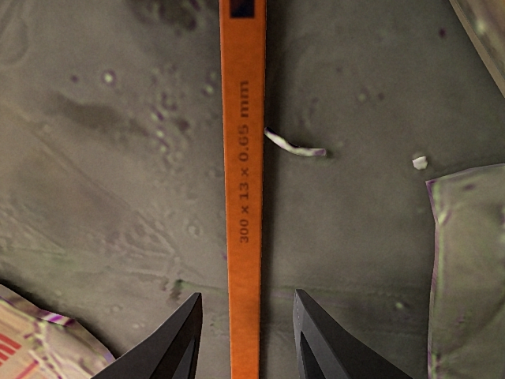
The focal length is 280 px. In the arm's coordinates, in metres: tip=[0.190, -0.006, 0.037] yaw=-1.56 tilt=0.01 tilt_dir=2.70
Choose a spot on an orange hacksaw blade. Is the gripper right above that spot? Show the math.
Orange hacksaw blade: pixel (248, 43)
Spot straight below the gripper: (248, 276)
Error right in the image ≈ -0.001 m
Error up in the image ≈ 0.093 m
Image right, in the arm's axes = (cos(yaw), sin(yaw)) = (cos(-1.56), sin(-1.56)) = (0.011, -1.000)
Image up, in the arm's axes = (-sin(yaw), cos(yaw)) = (1.000, 0.011)
Move = error right * image right + error up * image up = -0.001 * (0.011, -1.000) + 0.093 * (1.000, 0.011) = (0.093, 0.002) m
Goal = tip + move = (0.190, -0.006) + (0.093, 0.002) = (0.283, -0.004) m
Length of the move = sqrt(0.093^2 + 0.002^2) = 0.093 m
Lined up (within 0.02 m)? 0.093 >= 0.02, so no
